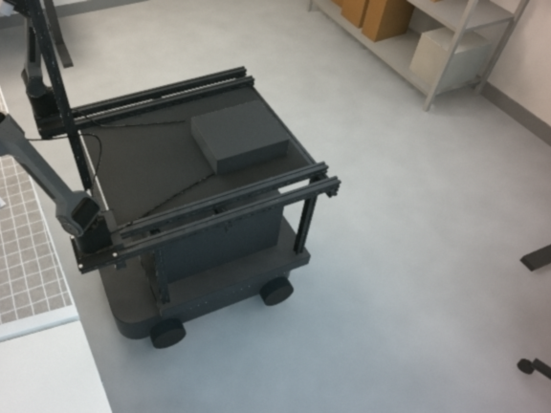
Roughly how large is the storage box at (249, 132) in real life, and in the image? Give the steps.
Actual size: about 27.4 cm
Edges: (200, 148), (278, 124)
Apparent size = sqrt((278 - 200)^2 + (148 - 124)^2) = 82 px
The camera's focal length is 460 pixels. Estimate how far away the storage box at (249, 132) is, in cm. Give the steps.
Distance from the camera = focal length * actual size / apparent size = 460 * 27.4 / 82 = 153.7 cm
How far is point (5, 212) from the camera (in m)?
1.352
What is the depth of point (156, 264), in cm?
150.1
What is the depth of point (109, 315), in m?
1.954
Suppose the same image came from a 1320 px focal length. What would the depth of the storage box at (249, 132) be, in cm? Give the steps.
Distance from the camera = focal length * actual size / apparent size = 1320 * 27.4 / 82 = 441.1 cm
